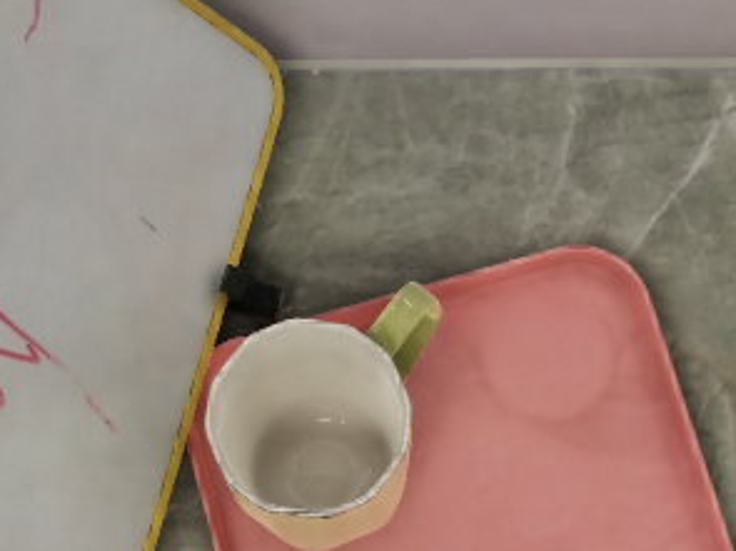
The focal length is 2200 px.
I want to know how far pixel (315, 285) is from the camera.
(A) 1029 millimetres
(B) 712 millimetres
A

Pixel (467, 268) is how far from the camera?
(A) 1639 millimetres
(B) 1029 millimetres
B

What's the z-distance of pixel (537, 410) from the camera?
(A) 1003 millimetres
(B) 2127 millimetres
A

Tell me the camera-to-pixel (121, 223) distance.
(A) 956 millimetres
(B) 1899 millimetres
A

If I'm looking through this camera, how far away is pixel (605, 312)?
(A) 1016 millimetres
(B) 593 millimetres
A

